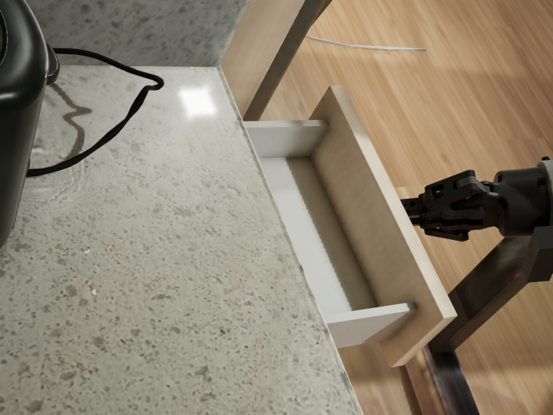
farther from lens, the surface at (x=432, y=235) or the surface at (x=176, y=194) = surface at (x=432, y=235)
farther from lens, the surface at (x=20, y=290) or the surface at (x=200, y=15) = surface at (x=200, y=15)
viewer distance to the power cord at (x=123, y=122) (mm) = 737
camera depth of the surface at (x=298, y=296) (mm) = 752
